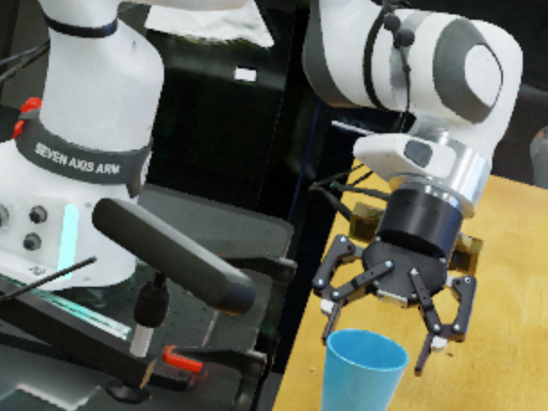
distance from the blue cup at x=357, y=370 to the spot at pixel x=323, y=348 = 0.21m
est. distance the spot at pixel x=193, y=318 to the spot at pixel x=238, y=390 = 0.13m
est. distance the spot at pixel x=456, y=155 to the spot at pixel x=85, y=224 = 0.37m
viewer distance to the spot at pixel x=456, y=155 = 2.41m
